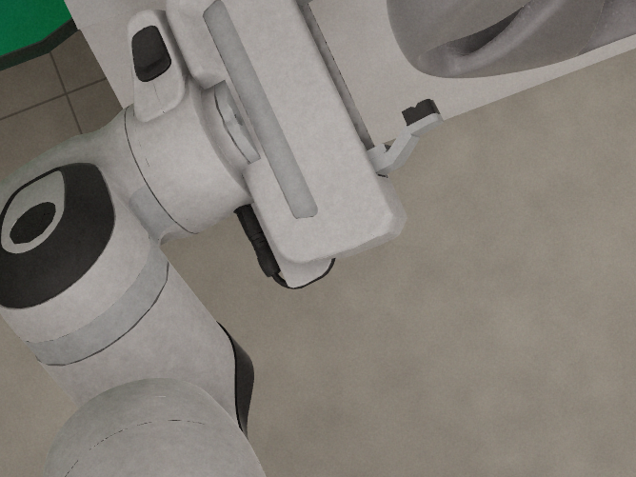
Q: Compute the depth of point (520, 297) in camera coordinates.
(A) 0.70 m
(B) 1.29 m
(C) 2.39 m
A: (C)
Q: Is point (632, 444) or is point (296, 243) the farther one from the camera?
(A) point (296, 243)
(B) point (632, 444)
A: (B)
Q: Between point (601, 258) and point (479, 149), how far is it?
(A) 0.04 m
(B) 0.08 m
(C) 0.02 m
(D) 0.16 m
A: (D)
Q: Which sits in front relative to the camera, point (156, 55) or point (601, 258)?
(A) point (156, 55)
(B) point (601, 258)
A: (A)
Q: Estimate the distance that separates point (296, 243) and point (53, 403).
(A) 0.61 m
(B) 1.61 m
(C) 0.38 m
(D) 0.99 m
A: (D)
